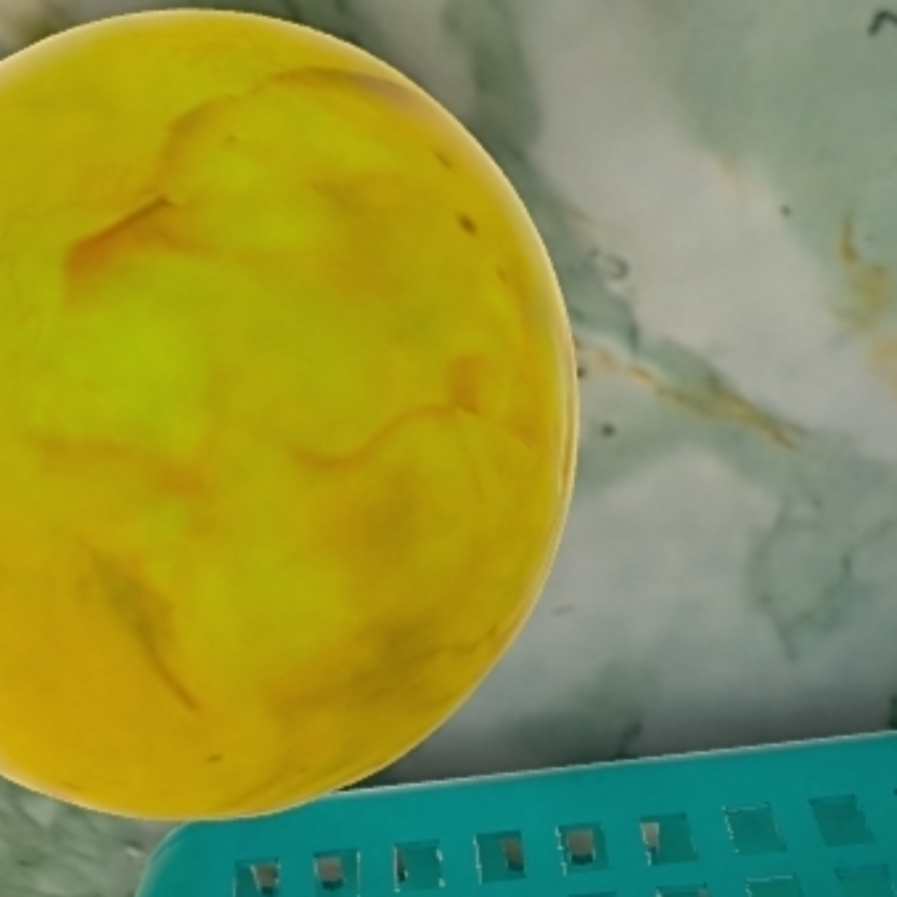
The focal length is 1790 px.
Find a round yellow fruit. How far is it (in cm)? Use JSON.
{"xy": [281, 329], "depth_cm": 13.1}
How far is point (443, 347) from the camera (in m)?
0.136
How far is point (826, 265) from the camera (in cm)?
19.7
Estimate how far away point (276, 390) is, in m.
0.130
